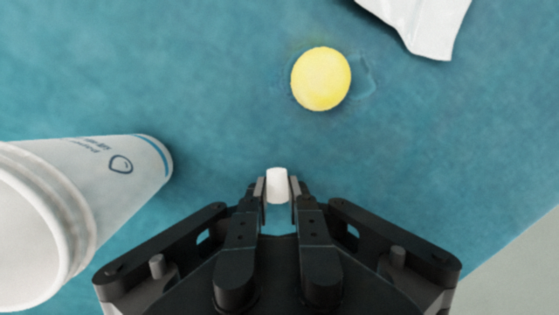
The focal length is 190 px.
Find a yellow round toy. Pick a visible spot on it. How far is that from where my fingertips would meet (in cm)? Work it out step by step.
Where the fingertips would meet: pixel (277, 191), depth ~ 15.3 cm
Yellow round toy: pixel (308, 84), depth ~ 13.7 cm
Forward = object depth - fingertip depth = 13.7 - 15.3 = -1.6 cm
Right of the fingertips ~ 2.3 cm
Down from the fingertips ~ -7.9 cm
Straight-line distance = sqrt(forward**2 + right**2 + down**2) = sqrt((-1.6)**2 + 2.3**2 + (-7.9)**2) = 8.4 cm
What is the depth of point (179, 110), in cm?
16.0
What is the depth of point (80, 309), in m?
0.218
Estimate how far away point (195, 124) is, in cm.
16.3
